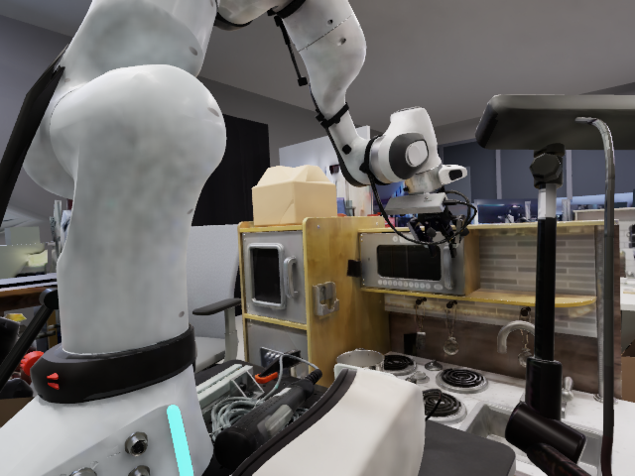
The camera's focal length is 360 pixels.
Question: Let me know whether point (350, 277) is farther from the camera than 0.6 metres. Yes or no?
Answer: Yes.

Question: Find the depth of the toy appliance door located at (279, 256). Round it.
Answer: 0.95 metres.

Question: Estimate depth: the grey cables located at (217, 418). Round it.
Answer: 0.50 metres.

